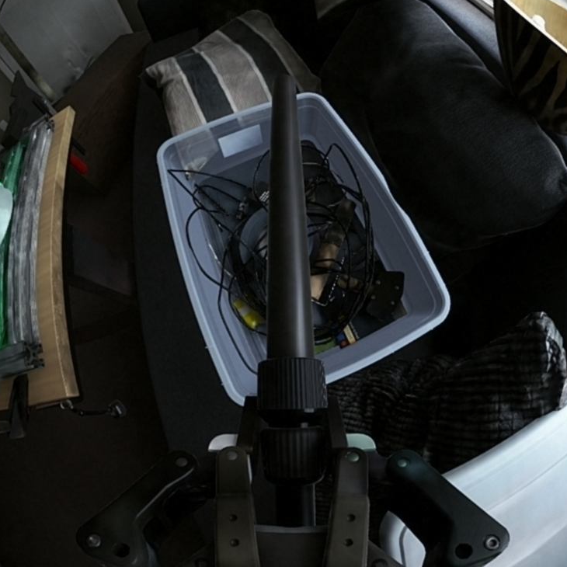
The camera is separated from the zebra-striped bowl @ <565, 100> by 18cm.
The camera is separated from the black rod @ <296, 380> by 12cm.
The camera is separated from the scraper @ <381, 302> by 53cm.
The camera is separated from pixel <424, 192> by 40cm.
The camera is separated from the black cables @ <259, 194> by 63cm.
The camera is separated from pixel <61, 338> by 33cm.
